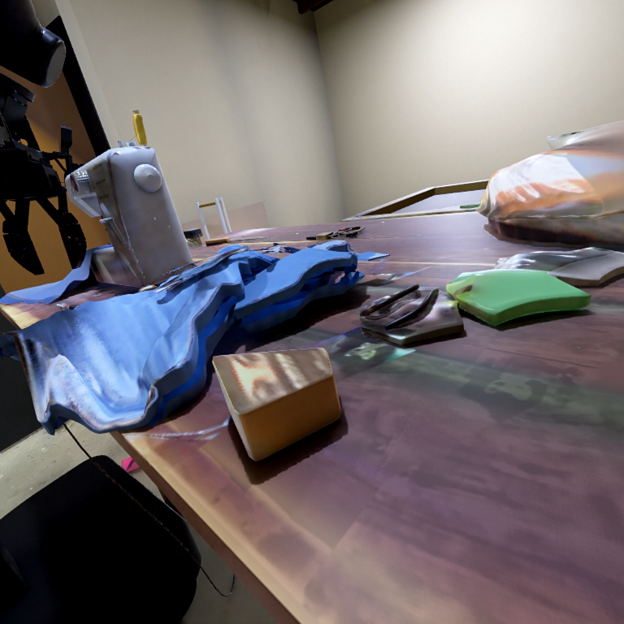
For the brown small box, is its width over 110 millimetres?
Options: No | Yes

No

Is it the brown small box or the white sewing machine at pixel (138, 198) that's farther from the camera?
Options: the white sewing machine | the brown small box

the white sewing machine

